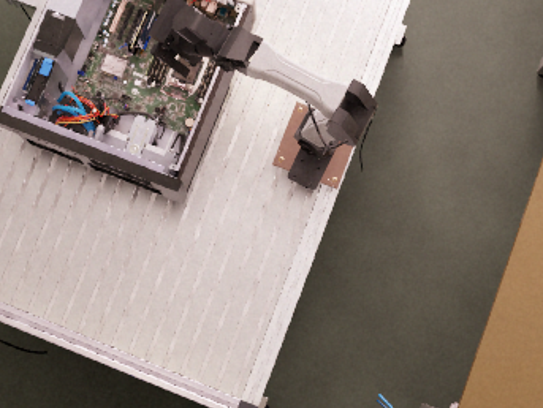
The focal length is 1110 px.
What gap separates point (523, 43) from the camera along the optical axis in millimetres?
3361

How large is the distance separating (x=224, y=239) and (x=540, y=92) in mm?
1327

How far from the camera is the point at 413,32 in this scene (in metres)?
3.367

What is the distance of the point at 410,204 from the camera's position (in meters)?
3.298

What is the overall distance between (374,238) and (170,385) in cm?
105.7

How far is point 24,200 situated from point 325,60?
74.7cm

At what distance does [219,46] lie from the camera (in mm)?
2066

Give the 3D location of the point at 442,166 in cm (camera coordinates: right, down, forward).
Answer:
(50.2, -11.1, 331.3)

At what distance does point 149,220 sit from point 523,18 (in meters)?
1.495

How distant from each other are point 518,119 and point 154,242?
135.6 centimetres

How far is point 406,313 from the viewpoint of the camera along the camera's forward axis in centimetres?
325.7

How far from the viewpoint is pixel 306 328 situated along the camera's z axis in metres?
3.253

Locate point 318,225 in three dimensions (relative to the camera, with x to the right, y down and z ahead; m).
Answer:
(0.104, 0.046, 2.465)

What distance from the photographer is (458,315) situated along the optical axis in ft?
10.684

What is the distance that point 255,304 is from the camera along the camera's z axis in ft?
7.995

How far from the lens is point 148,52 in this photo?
98.26 inches

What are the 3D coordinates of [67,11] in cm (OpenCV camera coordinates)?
(-44.0, -41.4, 235.6)

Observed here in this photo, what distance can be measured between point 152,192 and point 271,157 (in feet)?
0.904
